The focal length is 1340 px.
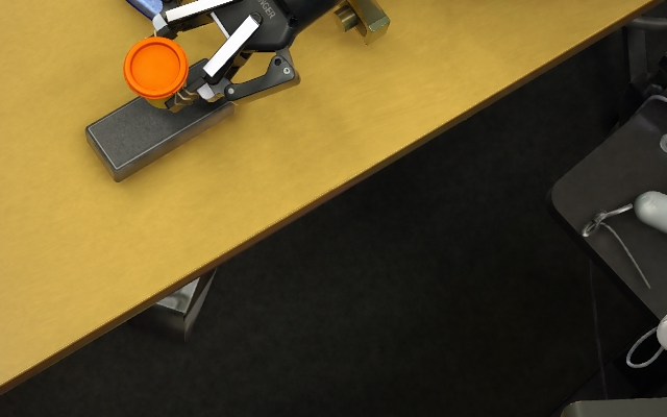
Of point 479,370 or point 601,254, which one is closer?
point 601,254

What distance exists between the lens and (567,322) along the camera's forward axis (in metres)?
2.211

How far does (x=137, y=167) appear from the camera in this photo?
1148mm

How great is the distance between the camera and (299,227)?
2.214m

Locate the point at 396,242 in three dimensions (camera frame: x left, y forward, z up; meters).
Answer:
(-0.105, 2.223, -0.056)

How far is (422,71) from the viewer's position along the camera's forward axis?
4.010 ft

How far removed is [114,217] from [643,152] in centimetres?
52.2

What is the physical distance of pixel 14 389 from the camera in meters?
2.091

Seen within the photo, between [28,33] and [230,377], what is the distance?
1035mm

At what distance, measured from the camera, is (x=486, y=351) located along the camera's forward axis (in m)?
2.183

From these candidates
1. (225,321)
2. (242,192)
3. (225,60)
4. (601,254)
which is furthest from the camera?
(225,321)

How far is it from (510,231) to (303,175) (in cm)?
111.9

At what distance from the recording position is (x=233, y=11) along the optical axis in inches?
41.89

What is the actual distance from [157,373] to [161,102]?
1101 mm

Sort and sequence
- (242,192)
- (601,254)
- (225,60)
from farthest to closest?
(601,254) > (242,192) > (225,60)

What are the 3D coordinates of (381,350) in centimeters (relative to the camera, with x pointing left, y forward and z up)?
(-7.8, 216.6, -23.0)

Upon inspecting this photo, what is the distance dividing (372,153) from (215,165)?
0.140 metres

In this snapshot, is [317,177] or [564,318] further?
[564,318]

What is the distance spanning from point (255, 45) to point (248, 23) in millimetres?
19

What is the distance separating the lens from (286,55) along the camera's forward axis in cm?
106.2

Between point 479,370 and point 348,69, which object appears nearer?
point 348,69

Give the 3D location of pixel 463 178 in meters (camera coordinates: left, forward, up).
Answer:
(-0.220, 2.267, 0.050)

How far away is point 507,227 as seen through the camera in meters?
2.249
